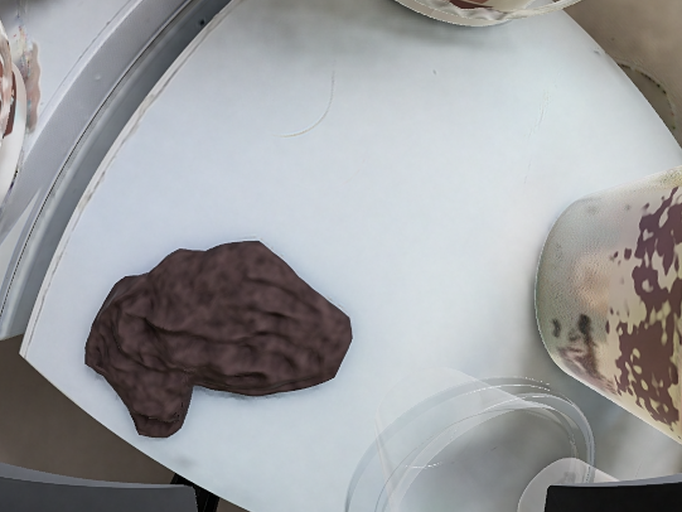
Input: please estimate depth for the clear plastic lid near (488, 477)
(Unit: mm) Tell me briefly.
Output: 127 millimeters.
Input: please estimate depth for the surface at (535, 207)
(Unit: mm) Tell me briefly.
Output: 247 millimeters.
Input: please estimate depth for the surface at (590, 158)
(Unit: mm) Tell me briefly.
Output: 254 millimeters.
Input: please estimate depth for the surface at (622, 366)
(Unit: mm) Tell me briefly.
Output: 152 millimeters.
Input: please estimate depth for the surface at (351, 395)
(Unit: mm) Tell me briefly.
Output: 233 millimeters.
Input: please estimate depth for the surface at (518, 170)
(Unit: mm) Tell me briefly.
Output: 245 millimeters.
